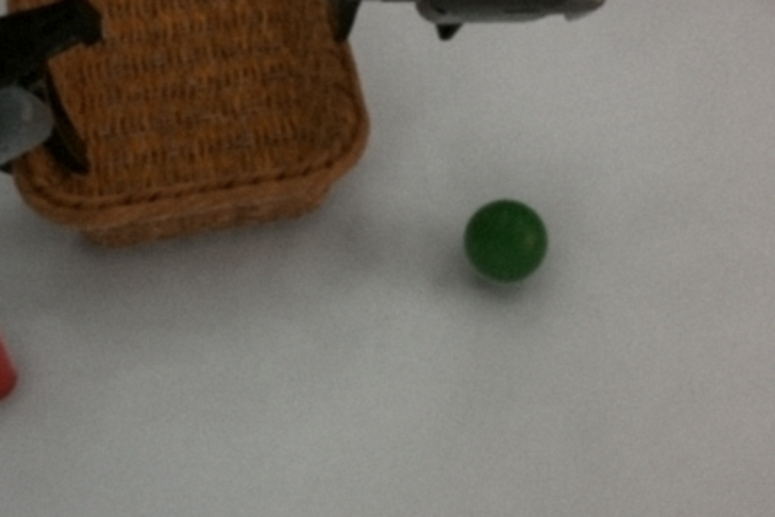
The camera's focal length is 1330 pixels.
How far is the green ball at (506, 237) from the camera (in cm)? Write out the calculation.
True size ≈ 4.5 cm
Opposite edges: (506, 198), (506, 285)
Size in the image = 285 - 198 = 87 px
Depth = focal length × true size / size in the image = 1330 × 4.5 / 87 = 68.8 cm
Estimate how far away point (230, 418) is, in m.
0.668
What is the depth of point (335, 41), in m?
0.703
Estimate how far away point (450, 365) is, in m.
0.683
